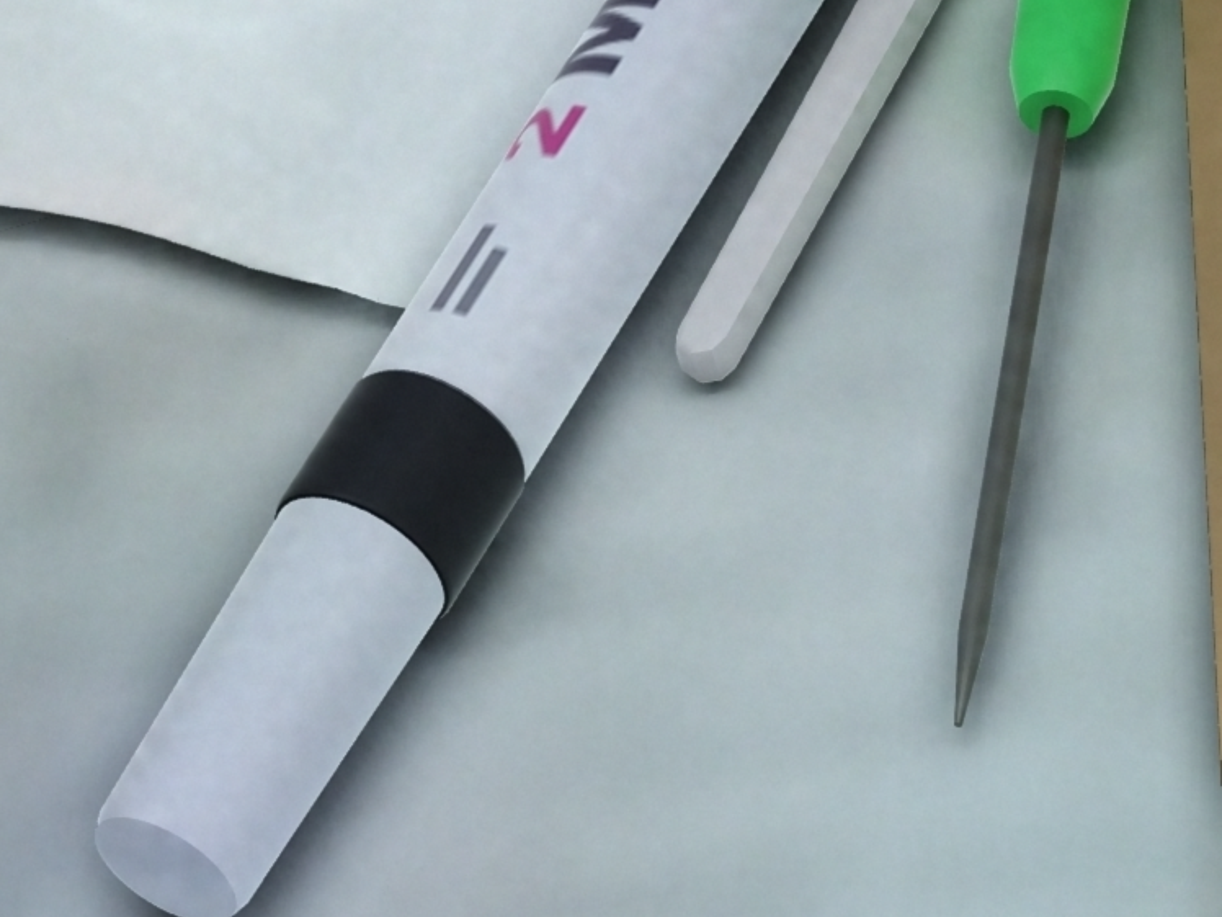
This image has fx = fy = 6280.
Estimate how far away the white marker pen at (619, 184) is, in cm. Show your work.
Real size ≈ 1.4 cm
Opposite edges: (524, 125), (684, 225)
Size in pixels = √((684 − 524)² + (225 − 125)²) = 189 px
Distance = focal length × real size ÷ size in pixels = 6280 × 1.4 ÷ 189 = 46.5 cm
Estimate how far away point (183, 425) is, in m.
0.490
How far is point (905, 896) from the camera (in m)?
0.438
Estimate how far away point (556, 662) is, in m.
0.462
